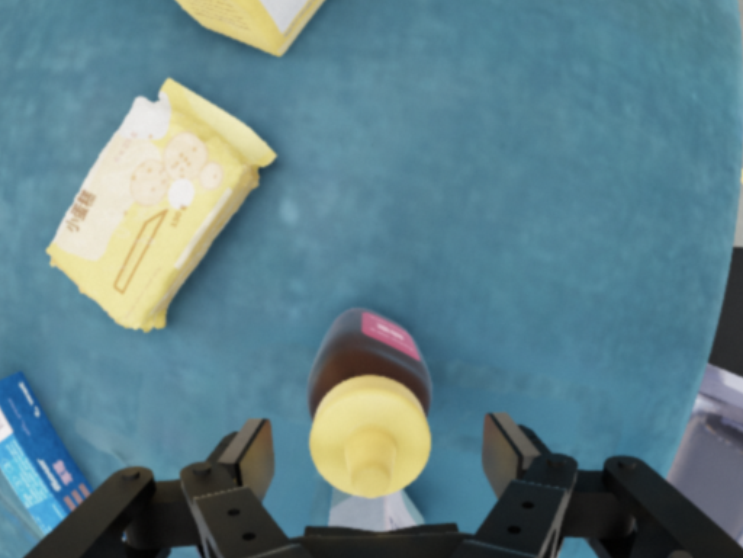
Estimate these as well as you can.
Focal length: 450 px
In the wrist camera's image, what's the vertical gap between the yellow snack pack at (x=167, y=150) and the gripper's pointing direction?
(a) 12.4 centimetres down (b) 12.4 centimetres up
b

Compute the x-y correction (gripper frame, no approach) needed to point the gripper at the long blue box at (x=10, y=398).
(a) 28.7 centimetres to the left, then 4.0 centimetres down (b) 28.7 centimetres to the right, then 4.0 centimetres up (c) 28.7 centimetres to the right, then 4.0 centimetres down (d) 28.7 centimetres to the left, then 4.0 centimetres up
a

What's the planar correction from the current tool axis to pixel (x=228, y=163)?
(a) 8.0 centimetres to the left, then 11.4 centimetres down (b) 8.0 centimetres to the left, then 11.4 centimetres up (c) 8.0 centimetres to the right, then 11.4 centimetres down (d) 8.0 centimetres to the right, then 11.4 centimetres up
b

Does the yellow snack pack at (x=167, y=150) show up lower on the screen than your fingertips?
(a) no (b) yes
a

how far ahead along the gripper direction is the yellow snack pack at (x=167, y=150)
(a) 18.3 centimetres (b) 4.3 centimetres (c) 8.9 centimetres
c

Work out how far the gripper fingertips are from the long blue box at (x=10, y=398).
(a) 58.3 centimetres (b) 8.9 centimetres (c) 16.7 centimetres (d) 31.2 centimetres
d

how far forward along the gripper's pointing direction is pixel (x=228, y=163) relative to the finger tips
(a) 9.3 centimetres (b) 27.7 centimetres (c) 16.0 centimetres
a

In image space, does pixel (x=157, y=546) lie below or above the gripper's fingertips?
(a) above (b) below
b

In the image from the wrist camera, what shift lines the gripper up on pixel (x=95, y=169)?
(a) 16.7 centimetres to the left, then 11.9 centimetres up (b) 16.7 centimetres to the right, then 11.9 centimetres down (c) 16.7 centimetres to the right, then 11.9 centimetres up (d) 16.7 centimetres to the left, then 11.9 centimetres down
a

